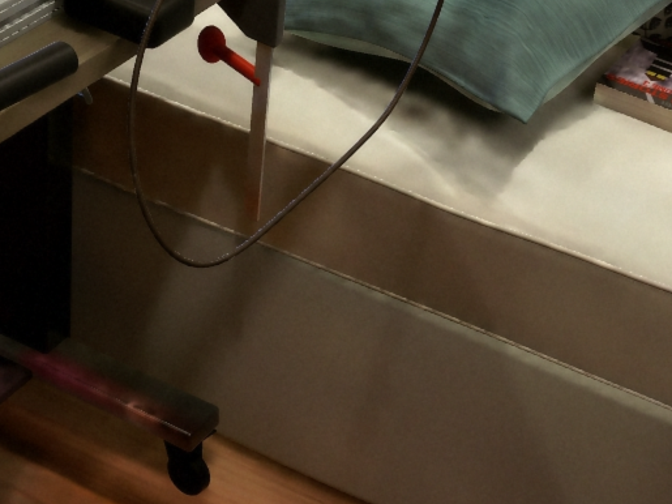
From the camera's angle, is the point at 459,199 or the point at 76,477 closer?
the point at 459,199

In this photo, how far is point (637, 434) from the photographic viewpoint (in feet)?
5.38

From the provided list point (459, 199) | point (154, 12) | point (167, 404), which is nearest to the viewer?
point (154, 12)

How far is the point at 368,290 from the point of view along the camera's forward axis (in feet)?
5.68

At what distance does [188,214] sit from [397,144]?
0.904 ft

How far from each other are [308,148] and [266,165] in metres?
0.06

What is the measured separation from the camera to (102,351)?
199.9 centimetres

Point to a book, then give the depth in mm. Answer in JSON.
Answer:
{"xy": [643, 90], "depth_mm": 1744}

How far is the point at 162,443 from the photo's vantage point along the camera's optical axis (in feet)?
6.47

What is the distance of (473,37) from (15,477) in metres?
0.76

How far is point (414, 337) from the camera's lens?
1727 mm

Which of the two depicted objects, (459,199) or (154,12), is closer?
(154,12)

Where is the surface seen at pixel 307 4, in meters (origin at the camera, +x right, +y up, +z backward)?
(-0.031, 0.266, -1.721)

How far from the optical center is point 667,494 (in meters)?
1.66

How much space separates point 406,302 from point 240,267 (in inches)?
8.18

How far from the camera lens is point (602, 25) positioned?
166.3 cm

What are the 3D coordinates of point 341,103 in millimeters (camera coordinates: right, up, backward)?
(6, 158, -1706)

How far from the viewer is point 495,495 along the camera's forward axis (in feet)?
5.86
